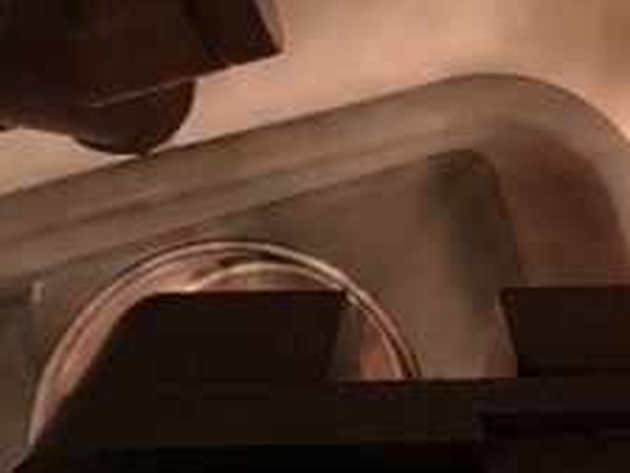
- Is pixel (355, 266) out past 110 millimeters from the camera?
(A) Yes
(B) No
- A
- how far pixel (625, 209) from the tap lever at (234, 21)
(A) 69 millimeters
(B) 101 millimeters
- B
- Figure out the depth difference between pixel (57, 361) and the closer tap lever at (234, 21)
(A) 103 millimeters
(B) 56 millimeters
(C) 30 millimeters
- B
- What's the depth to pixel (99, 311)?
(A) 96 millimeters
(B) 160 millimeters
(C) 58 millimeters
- B
